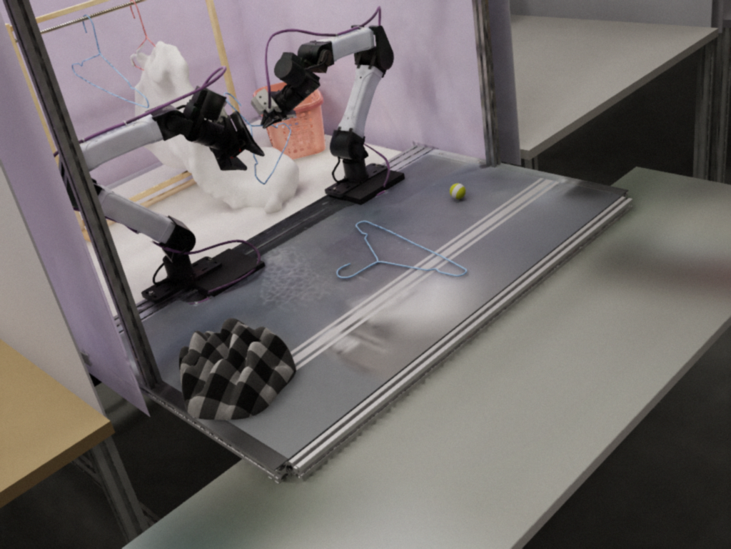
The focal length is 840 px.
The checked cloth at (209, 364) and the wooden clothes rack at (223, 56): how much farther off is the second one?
0.96 meters.
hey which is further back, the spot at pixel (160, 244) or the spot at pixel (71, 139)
The spot at pixel (160, 244).
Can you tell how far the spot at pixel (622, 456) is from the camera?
2.37 meters.
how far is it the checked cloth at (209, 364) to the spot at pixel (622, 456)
1.34 meters.
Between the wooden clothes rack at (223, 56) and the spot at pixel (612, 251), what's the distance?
1.32 meters.
